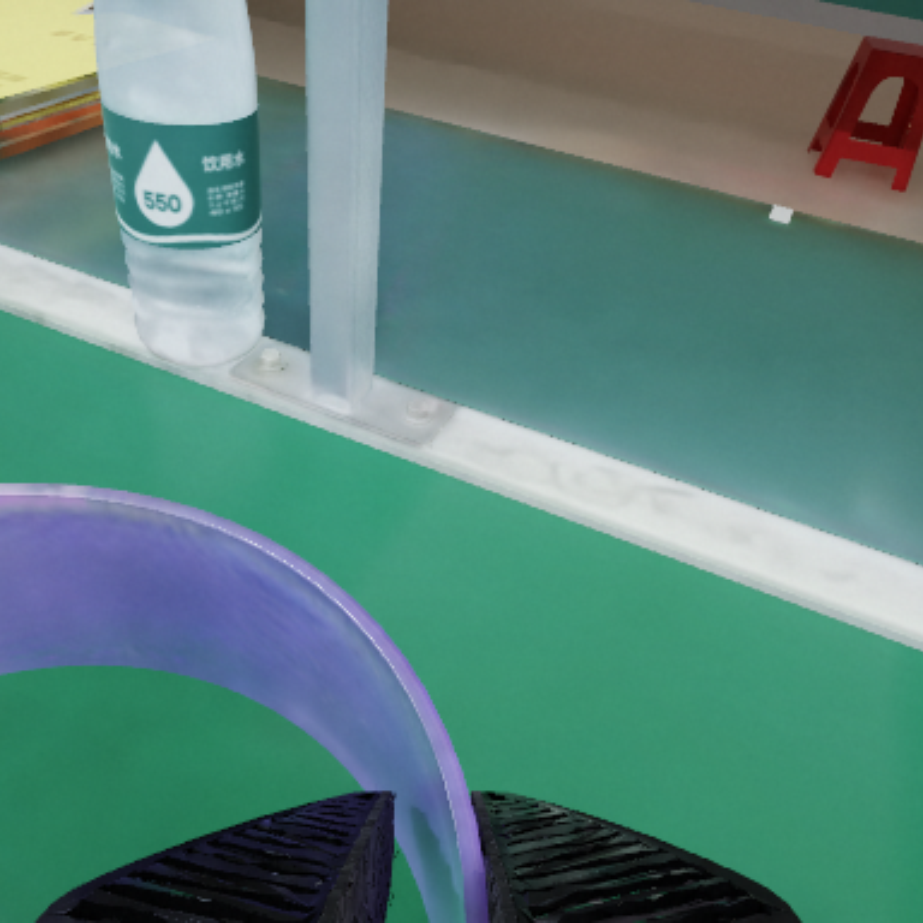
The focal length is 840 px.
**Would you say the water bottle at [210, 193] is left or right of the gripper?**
Left

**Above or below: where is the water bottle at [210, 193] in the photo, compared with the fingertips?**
Above

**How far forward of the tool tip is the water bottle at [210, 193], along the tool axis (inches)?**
9.5 in

